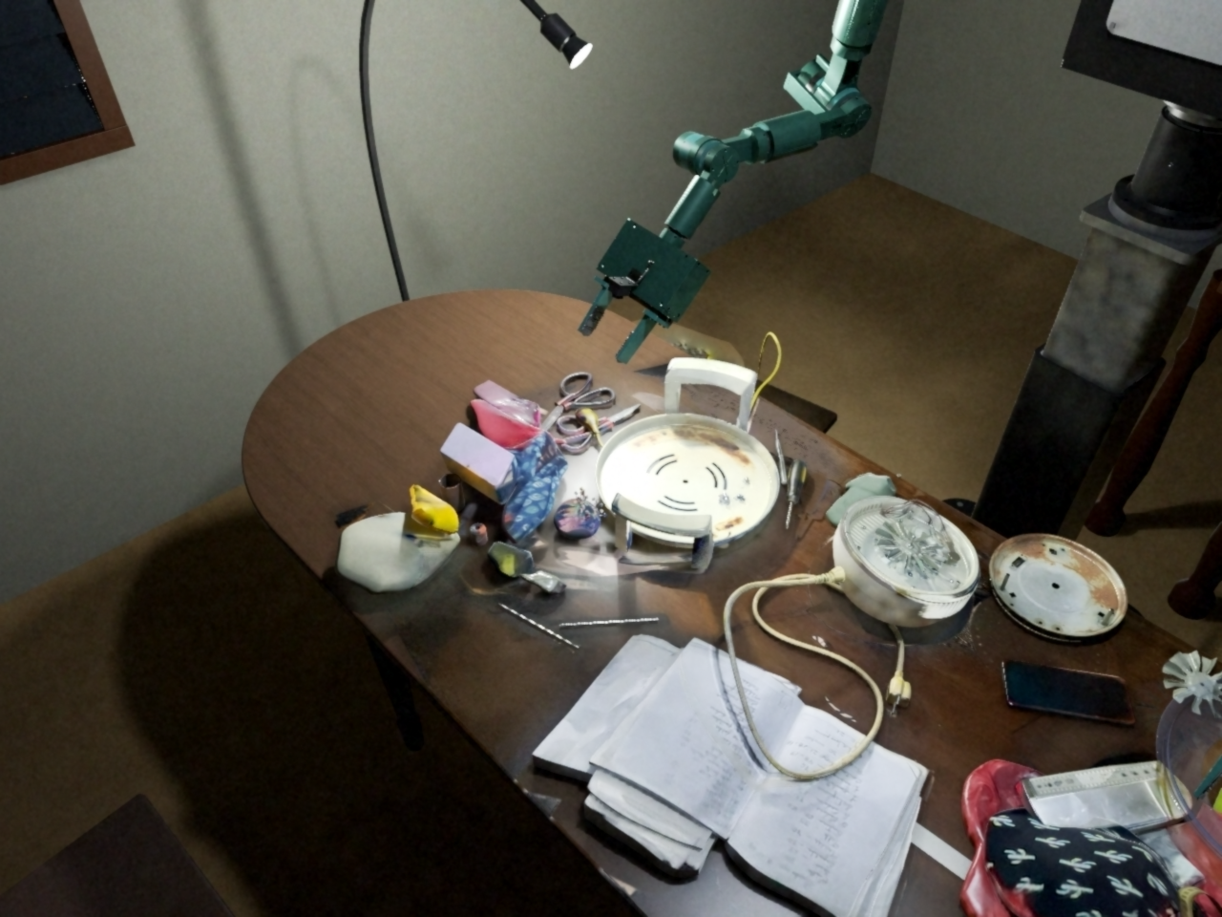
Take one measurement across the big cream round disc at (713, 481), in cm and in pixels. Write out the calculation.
Real size ~ 29.1 cm
Edge pixels: (602, 448), (776, 500)
Size in pixels = sqrt((776 - 602)**2 + (500 - 448)**2) = 182 px
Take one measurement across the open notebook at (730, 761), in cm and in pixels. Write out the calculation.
Real size ~ 42.2 cm
Edge pixels: (589, 687), (906, 854)
Size in pixels = sqrt((906 - 589)**2 + (854 - 687)**2) = 358 px
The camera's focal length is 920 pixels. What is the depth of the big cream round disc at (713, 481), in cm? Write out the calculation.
Distance = focal length * real size / size in pixels = 920 * 29.1 / 182 = 147.1 cm
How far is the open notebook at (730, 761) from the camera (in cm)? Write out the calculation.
Distance = focal length * real size / size in pixels = 920 * 42.2 / 358 = 108.4 cm
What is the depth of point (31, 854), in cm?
181.7
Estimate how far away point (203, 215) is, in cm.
210.1
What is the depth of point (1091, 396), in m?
1.309
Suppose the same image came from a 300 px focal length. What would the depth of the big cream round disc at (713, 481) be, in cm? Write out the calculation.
Distance = focal length * real size / size in pixels = 300 * 29.1 / 182 = 48.0 cm
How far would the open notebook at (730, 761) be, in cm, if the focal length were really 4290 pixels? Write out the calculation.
Distance = focal length * real size / size in pixels = 4290 * 42.2 / 358 = 505.7 cm
